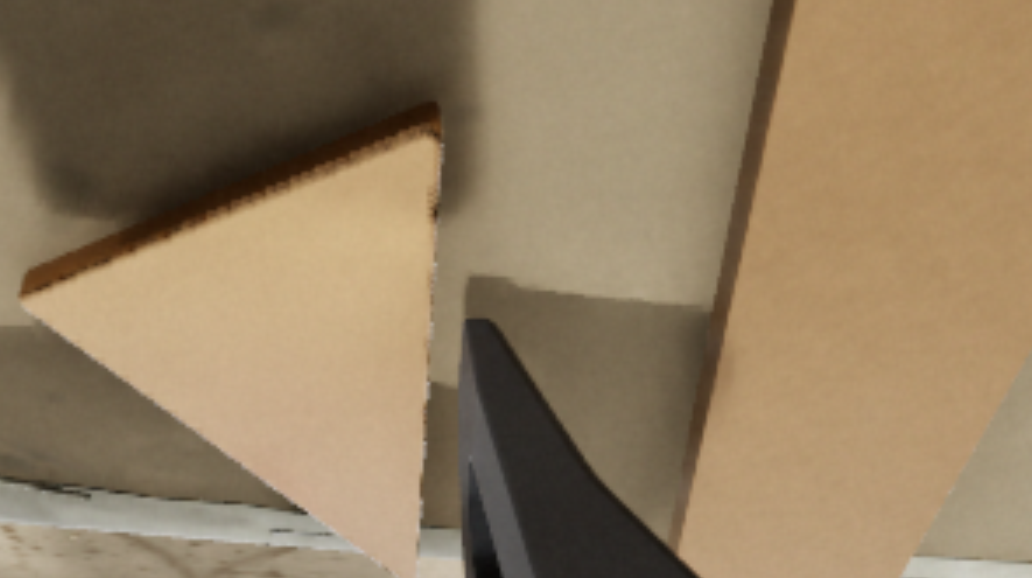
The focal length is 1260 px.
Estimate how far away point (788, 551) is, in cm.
19.1
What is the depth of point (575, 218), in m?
0.137
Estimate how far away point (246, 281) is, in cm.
13.8
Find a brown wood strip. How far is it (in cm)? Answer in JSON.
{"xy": [872, 348], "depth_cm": 14.6}
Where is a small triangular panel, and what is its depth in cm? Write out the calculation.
Position in the image: (274, 285)
Edge pixels: (45, 322), (429, 345)
Size in pixels = sqrt((429 - 45)**2 + (345 - 322)**2) = 385 px
Actual size ~ 4.4 cm
Distance from the camera = focal length * actual size / size in pixels = 1260 * 4.4 / 385 = 14.4 cm
